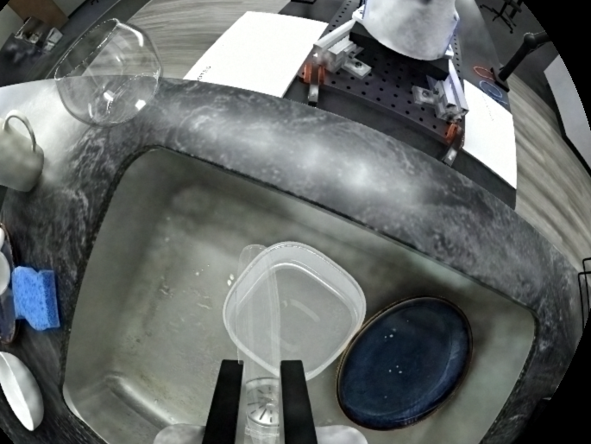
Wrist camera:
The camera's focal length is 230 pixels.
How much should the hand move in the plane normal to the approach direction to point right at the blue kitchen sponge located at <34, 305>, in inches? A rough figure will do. 11 in left, 2 in down
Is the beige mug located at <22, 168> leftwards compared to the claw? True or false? true
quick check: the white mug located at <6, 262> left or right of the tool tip left
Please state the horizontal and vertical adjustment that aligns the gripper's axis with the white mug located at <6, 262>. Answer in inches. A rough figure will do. 17 in left, 1 in down
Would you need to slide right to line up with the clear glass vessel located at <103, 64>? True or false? false
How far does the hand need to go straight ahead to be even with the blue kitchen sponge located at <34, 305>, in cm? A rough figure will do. 10 cm
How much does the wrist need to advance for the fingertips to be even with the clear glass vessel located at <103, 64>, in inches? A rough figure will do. 3 in
